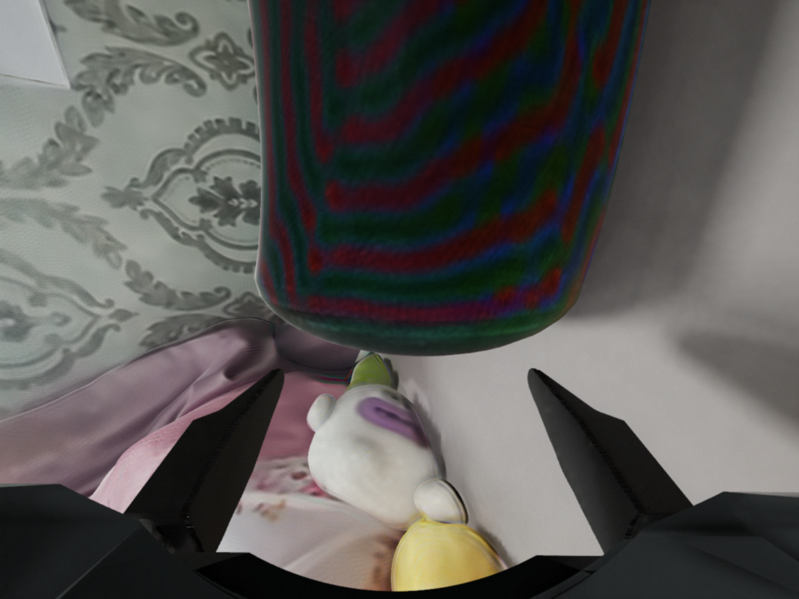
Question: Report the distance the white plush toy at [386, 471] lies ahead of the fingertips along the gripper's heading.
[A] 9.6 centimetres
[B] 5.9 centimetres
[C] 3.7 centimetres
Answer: A

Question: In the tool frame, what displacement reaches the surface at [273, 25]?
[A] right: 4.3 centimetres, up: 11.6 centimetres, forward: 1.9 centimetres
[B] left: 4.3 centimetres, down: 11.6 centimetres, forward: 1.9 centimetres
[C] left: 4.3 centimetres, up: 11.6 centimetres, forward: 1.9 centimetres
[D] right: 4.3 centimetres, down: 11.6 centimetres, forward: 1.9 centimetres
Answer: C

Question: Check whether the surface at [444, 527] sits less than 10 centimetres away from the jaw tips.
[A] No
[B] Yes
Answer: A

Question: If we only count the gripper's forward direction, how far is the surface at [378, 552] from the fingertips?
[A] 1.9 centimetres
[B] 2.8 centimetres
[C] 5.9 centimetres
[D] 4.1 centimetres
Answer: C

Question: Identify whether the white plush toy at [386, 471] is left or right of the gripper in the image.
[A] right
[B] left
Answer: B

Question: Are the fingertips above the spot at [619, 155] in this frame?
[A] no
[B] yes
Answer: A

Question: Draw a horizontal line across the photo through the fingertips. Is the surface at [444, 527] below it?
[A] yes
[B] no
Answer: A

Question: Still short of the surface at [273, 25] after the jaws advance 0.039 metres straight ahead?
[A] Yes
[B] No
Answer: B

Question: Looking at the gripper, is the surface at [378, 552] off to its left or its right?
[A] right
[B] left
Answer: B

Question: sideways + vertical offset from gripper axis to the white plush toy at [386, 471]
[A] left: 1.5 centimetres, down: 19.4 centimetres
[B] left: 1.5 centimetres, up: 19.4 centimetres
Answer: A

